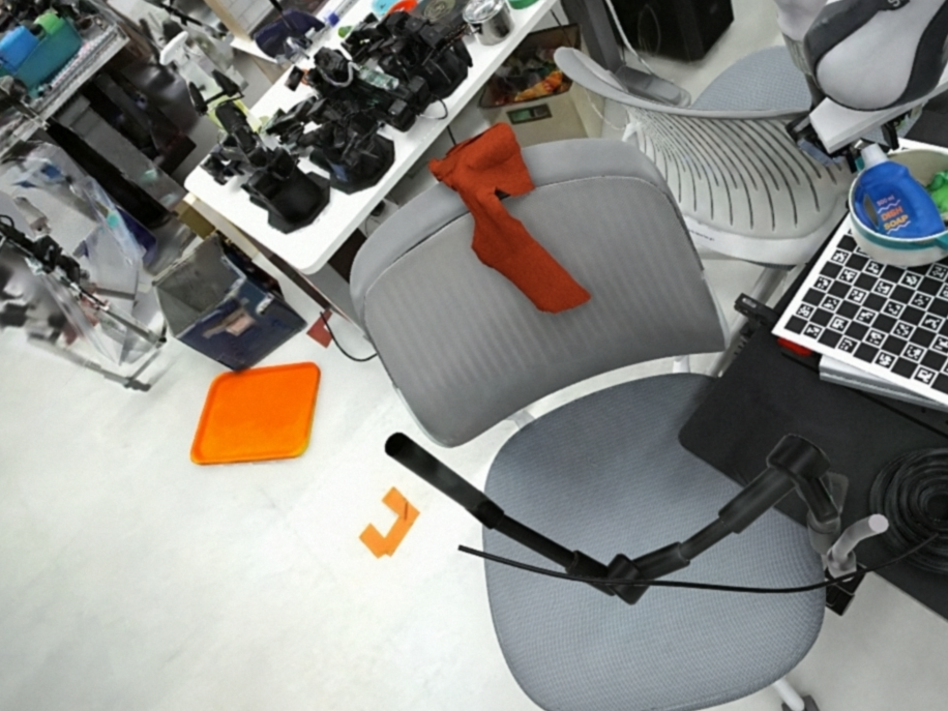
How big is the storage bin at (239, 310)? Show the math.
Real size ≈ 42.9 cm
Edges: (184, 254), (262, 359)
Size in the image = √((262 − 184)² + (359 − 254)²) = 131 px
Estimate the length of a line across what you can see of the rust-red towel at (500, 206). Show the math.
Real size ≈ 24.9 cm
Edges: (465, 139), (556, 313)
Size in the image = √((556 − 465)² + (313 − 139)²) = 196 px
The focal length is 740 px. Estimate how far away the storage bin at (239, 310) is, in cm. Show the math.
Depth = focal length × real size ÷ size in the image = 740 × 42.9 ÷ 131 = 242.3 cm
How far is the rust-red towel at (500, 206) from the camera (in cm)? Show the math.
Depth = focal length × real size ÷ size in the image = 740 × 24.9 ÷ 196 = 94.0 cm
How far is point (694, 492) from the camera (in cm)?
109.2
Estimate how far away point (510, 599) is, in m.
1.114
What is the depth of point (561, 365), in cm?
115.0
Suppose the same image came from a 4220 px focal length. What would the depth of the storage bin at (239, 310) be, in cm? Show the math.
Depth = focal length × real size ÷ size in the image = 4220 × 42.9 ÷ 131 = 1382.0 cm
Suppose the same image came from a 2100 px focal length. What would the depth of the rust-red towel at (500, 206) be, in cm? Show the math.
Depth = focal length × real size ÷ size in the image = 2100 × 24.9 ÷ 196 = 266.8 cm
